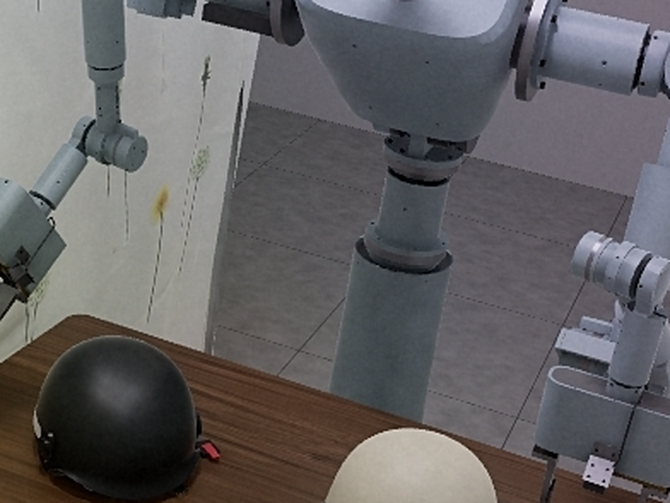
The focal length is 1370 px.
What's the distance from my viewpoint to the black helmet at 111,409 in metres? 1.70 metres.
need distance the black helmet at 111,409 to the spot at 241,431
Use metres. 0.27 metres.
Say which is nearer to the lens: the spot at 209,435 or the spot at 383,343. The spot at 209,435.
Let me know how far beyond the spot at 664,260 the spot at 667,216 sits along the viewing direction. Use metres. 0.30 metres.
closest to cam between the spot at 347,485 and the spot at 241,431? The spot at 347,485.
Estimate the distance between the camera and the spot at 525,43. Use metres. 1.78 metres.
